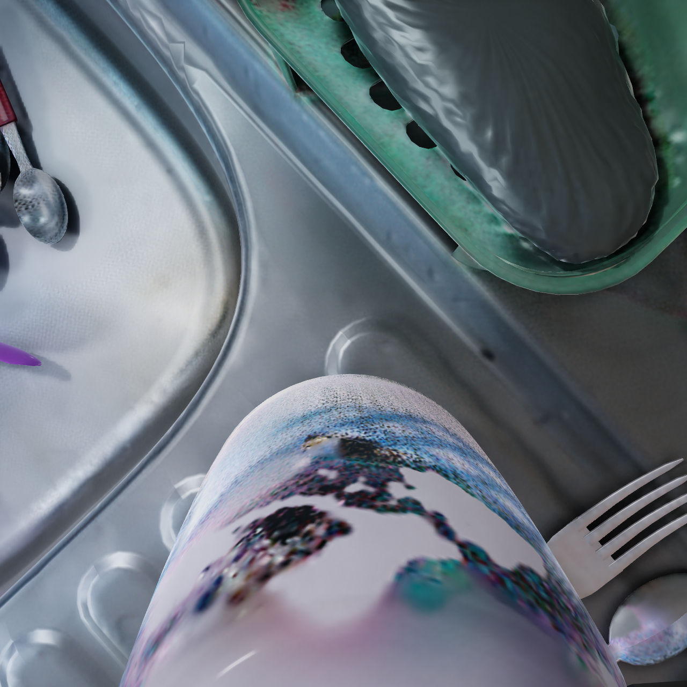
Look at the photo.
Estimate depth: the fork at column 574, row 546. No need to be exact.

Depth: 9 inches.

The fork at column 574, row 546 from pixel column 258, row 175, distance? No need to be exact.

About 7 inches apart.

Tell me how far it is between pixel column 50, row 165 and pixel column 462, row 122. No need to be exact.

The distance is about 11 inches.

